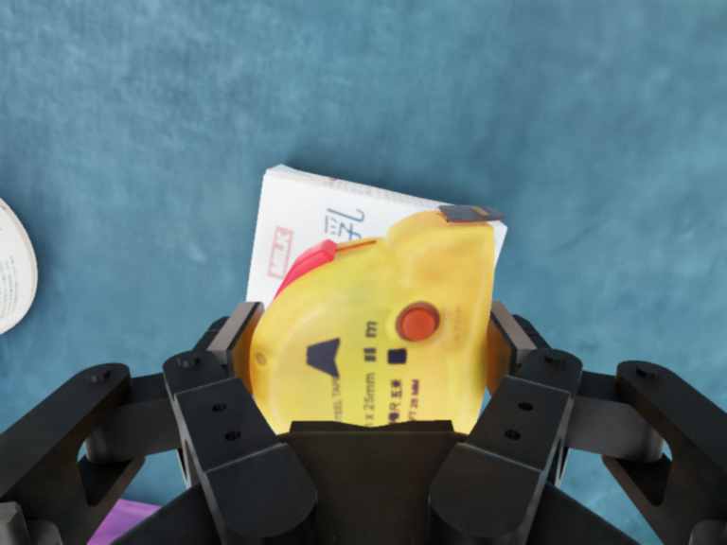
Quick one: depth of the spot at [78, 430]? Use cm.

The spot at [78, 430] sits about 8.6 cm away.

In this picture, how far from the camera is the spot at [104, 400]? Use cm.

It's 9.4 cm away.

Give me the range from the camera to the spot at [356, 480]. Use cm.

It's 7.3 cm away.

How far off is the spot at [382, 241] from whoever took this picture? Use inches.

About 5.1 in.

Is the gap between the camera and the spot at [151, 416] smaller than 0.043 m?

no

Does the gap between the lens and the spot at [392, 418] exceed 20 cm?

no

